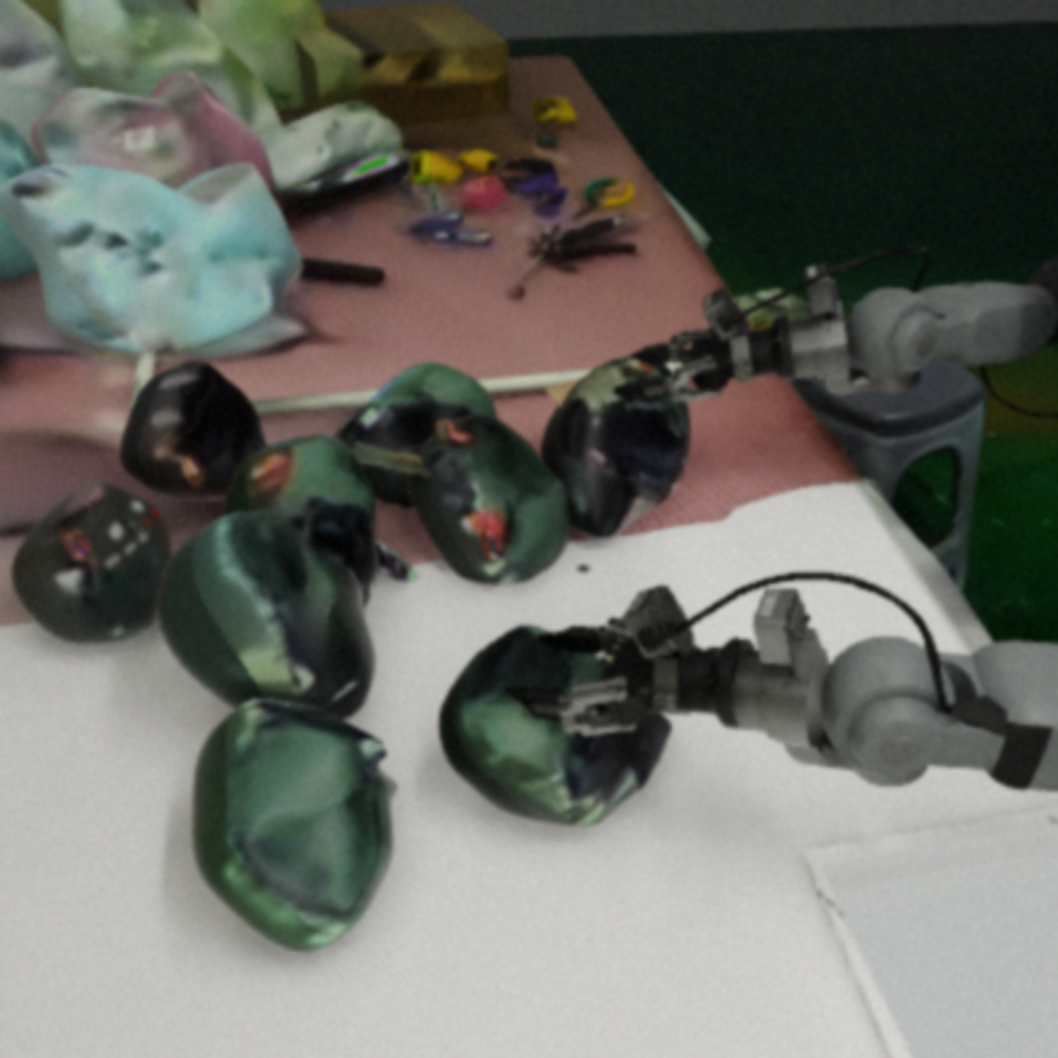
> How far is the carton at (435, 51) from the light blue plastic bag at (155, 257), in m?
Around 1.0 meters, point to point.
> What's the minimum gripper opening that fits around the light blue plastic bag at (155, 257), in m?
The light blue plastic bag at (155, 257): about 0.2 meters.
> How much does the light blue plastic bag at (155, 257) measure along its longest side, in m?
Roughly 0.4 meters at its longest.
